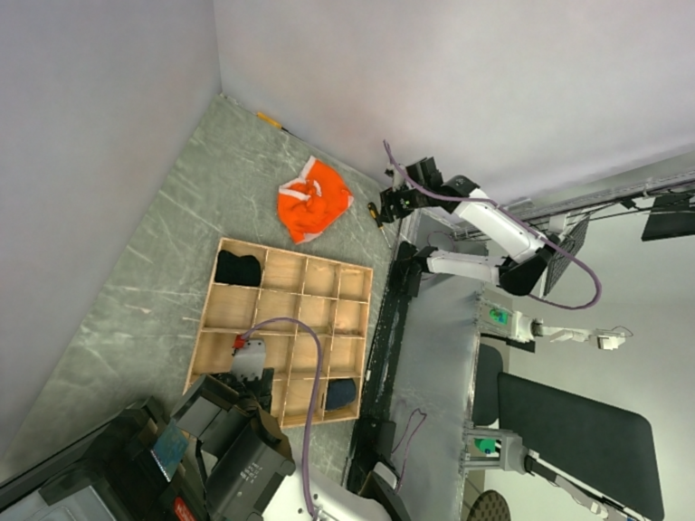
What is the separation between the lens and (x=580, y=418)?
1.08 metres

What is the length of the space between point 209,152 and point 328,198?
35.0 cm

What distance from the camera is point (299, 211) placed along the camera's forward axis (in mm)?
646

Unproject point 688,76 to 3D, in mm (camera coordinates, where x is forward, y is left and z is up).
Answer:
(375, -589, 318)

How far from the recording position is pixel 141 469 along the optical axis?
0.35 metres

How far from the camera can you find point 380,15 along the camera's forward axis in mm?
392

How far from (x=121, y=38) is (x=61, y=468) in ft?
1.90

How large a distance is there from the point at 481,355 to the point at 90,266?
1.78 metres

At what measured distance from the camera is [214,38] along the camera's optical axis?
19.29 inches

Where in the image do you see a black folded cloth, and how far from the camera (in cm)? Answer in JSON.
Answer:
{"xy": [239, 272], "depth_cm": 54.2}

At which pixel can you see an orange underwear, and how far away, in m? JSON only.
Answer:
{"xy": [319, 191], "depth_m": 0.698}

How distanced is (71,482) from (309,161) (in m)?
0.77

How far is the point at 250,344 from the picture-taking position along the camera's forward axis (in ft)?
1.37

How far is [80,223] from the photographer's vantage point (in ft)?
1.12

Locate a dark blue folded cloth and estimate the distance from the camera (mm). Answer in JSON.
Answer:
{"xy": [336, 394], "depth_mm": 620}

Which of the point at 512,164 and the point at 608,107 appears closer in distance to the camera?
the point at 608,107

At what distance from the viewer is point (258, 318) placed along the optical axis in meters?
0.59

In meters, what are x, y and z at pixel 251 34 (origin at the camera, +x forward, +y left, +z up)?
(0.476, 0.212, 0.496)

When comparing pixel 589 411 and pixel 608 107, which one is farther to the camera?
pixel 589 411

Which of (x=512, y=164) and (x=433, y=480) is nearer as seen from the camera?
(x=512, y=164)
